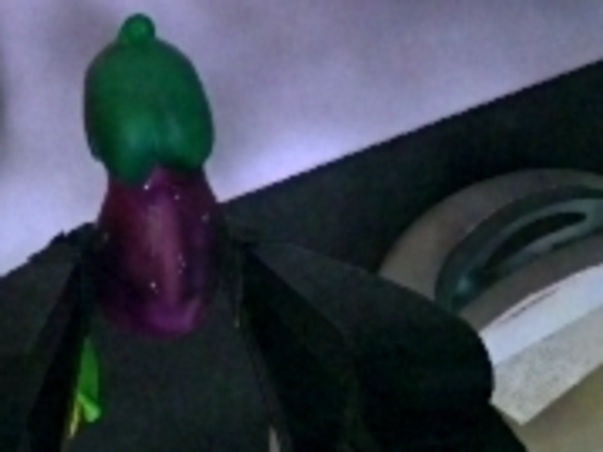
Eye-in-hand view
point (463, 48) depth (from camera): 0.18 m
depth reading for the purple eggplant at (180, 281): 0.12 m
estimated depth of point (429, 291): 0.20 m
dist point (281, 281) to the purple eggplant at (180, 281): 0.03 m
